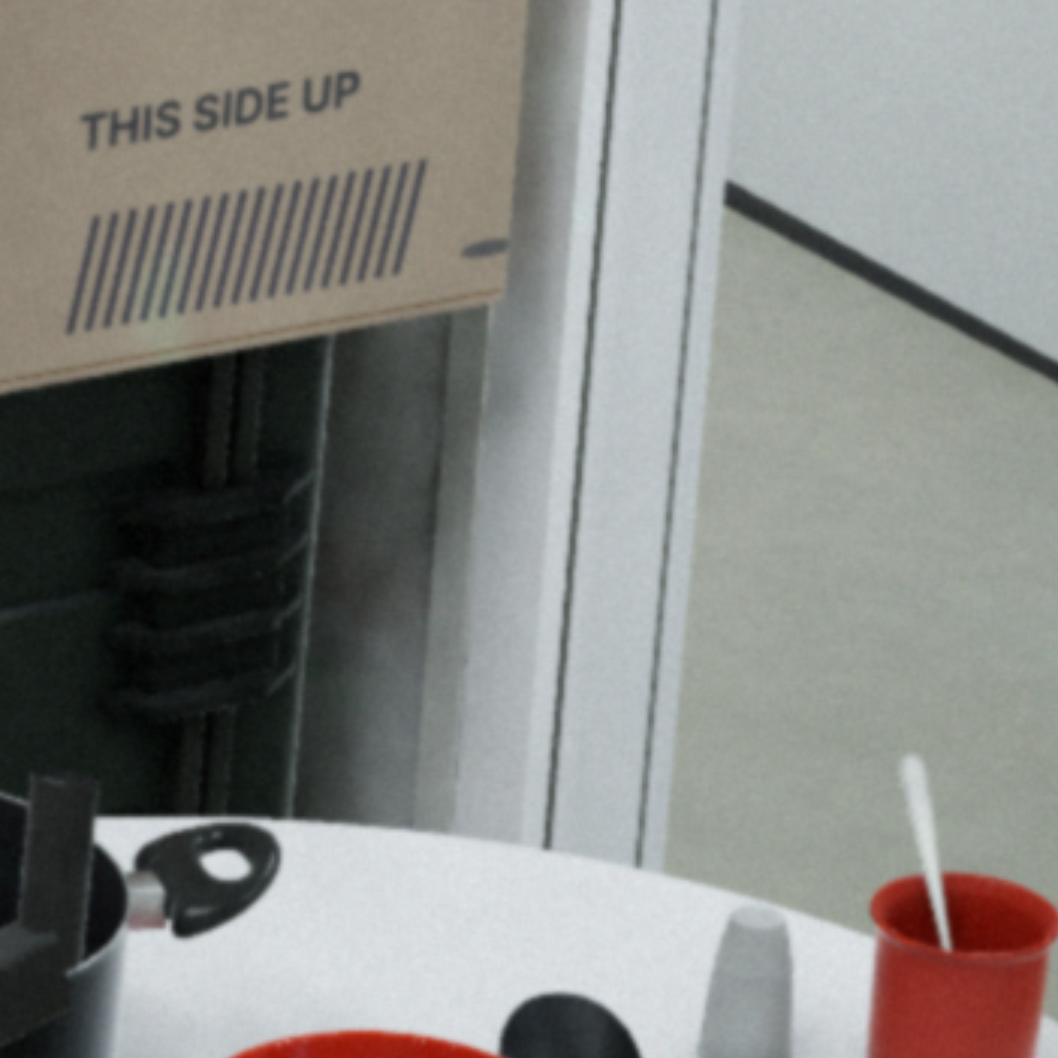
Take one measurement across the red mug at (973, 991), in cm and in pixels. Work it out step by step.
Actual size ≈ 7.9 cm
Edges: (871, 989), (1045, 993)
Size in pixels = √((1045 − 871)² + (993 − 989)²) = 174 px
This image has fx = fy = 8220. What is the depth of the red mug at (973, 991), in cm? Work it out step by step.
Distance from the camera = focal length × actual size / size in pixels = 8220 × 7.9 / 174 = 373.2 cm
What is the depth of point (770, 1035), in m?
3.759
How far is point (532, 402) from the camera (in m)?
4.176
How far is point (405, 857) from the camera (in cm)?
396.3
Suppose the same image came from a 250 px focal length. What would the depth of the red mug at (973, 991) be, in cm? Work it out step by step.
Distance from the camera = focal length × actual size / size in pixels = 250 × 7.9 / 174 = 11.4 cm
